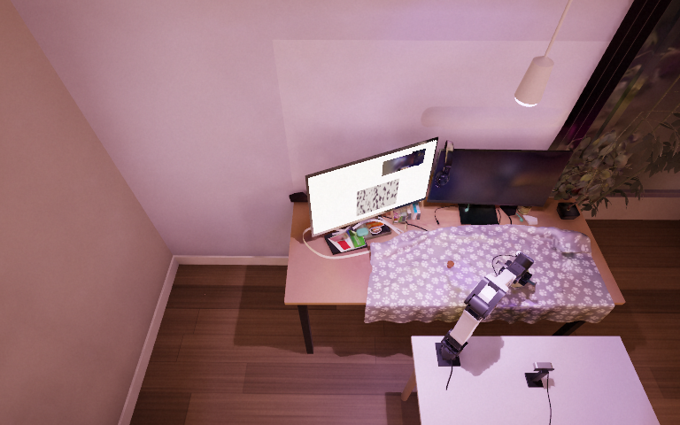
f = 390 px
- how far away is the potted plant at x=594, y=190 from the camera in this shot
Answer in m. Return JSON.
- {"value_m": 1.83}
- Tell me how far into the scene the spot at x=99, y=59 sits, measured from the camera. Answer in m. Return JSON.
- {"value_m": 1.53}
- Distance, the spot at x=367, y=57 to the spot at x=647, y=301? Answer in m. Return JSON.
- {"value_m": 2.51}
- Can you measure the leaflet at x=338, y=241 to the dark monitor at x=486, y=169? Answer in m. Return JSON.
- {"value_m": 0.78}
